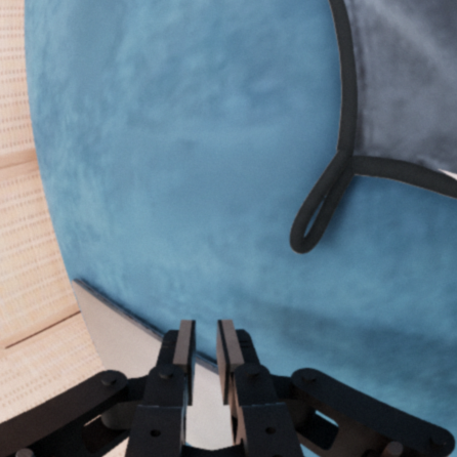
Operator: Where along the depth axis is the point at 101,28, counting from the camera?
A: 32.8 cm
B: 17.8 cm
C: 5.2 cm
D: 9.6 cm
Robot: B
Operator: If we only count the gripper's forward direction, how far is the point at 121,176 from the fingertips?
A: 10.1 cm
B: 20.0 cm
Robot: A
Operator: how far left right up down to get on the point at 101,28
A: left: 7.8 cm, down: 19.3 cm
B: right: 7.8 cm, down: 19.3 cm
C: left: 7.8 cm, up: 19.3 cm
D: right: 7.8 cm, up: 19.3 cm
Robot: C
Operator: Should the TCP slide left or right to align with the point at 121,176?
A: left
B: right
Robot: A
